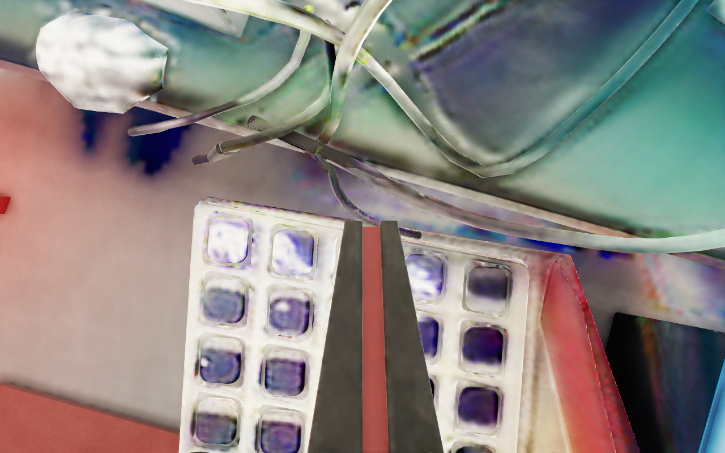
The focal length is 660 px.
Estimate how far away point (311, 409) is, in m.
0.656
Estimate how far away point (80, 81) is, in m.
0.315
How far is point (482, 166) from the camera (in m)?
0.322
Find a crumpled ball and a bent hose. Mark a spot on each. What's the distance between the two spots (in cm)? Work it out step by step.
Crumpled ball: at (118, 51), depth: about 31.2 cm
Bent hose: at (344, 68), depth: about 28.6 cm
Gap across the image: about 10.8 cm
Depth gap = 31.2 - 28.6 = 2.6 cm
Straight-line distance = sqrt(gap across the image^2 + depth gap^2) = sqrt(10.8^2 + 2.6^2) = 11.1 cm
